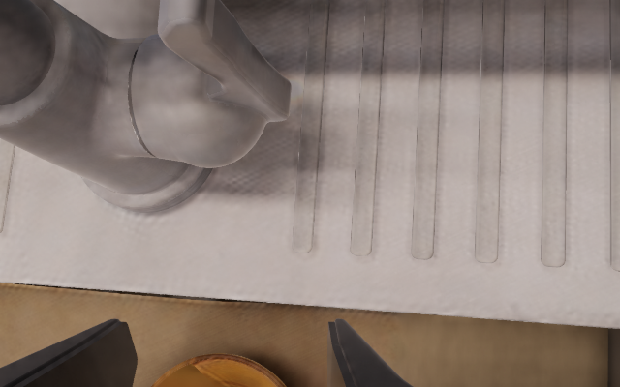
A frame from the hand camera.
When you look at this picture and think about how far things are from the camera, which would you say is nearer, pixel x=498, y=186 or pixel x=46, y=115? Pixel x=46, y=115
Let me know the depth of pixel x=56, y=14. Approx. 15.2 centimeters
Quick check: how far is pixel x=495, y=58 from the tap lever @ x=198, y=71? Approx. 9.4 centimeters
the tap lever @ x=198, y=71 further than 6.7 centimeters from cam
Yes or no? Yes
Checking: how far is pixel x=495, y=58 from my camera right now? Approx. 20.2 centimeters
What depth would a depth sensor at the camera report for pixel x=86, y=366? Approx. 9.1 centimeters
